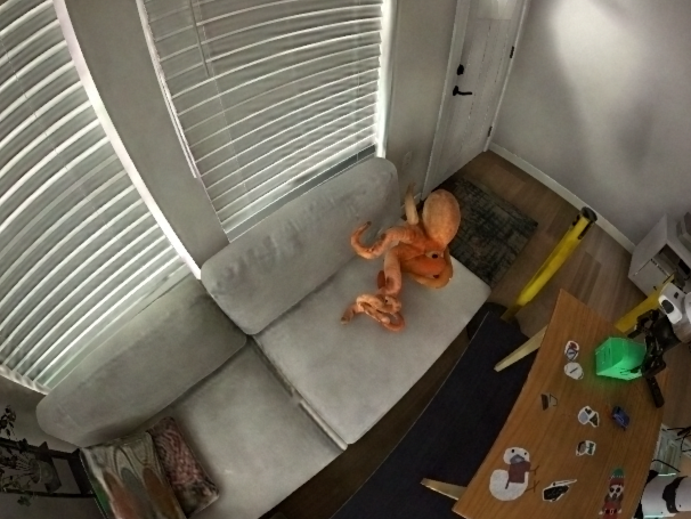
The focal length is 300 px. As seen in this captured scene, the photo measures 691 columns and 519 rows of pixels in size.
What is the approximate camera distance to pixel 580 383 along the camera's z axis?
0.523m

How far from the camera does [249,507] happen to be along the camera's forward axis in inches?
30.83

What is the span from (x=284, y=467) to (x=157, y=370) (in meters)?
0.549

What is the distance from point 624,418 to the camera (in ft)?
1.425

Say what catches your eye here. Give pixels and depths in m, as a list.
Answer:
- reddish mottled cushion [175, 461]: 0.791 m
- patterned cushion [147, 496]: 0.628 m

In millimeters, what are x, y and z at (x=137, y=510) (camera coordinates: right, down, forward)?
(-669, 802, 572)

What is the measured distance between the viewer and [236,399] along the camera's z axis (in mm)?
1014

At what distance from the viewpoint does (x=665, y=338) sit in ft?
1.155

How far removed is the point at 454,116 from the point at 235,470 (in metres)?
2.150

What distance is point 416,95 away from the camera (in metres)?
1.307

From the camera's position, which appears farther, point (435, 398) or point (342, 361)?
point (342, 361)

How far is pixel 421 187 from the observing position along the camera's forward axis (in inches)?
79.58

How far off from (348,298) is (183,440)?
0.877 metres

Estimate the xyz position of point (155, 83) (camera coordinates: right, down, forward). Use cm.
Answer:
(-45.7, -42.2, 54.7)

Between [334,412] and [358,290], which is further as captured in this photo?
[358,290]

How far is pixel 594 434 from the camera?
44.8cm

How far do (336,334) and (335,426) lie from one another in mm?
355

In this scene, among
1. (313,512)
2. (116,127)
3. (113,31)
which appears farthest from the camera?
(313,512)
